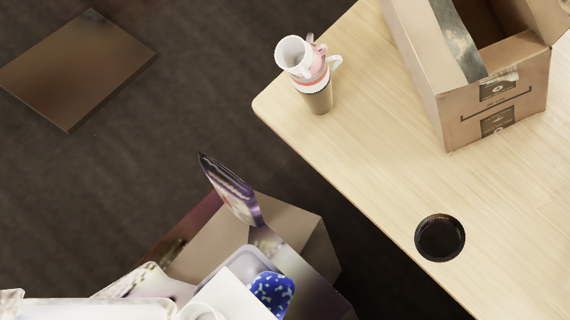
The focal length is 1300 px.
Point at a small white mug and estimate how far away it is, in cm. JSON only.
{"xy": [286, 58], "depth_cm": 230.9}
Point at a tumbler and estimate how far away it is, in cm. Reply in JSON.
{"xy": [315, 101], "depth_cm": 240.3}
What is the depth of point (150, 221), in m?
3.35
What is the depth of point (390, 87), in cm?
249.0
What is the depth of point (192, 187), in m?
3.37
